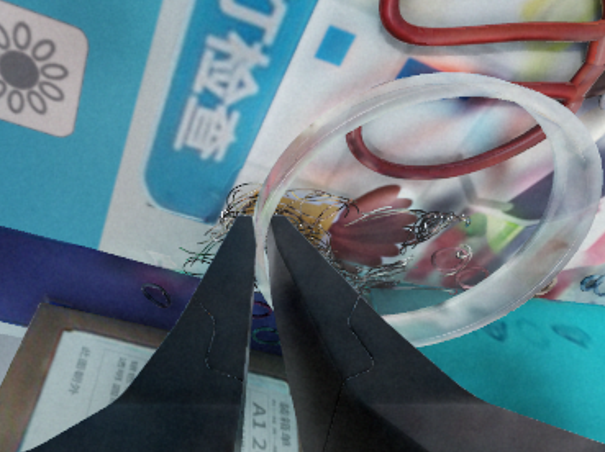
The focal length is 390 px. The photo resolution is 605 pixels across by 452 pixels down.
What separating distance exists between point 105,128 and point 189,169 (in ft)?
0.129

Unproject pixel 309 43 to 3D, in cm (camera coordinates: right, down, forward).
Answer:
(0.1, -6.8, 13.8)

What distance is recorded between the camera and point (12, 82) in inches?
4.87

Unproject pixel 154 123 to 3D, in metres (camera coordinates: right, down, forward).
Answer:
(-0.062, -0.042, 0.146)

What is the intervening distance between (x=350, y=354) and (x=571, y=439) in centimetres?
2.5

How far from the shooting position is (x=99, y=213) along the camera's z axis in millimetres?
170

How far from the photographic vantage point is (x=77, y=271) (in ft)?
0.638

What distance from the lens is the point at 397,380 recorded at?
0.200 ft

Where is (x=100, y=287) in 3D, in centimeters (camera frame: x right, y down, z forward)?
(-11.4, 3.4, 20.4)

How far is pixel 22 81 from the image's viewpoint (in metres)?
0.124

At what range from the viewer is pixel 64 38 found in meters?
0.119

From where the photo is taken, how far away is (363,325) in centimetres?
7.0

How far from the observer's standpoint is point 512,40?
146mm

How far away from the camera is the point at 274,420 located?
0.758 feet

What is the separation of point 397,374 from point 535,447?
0.72 inches

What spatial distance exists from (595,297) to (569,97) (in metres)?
0.140
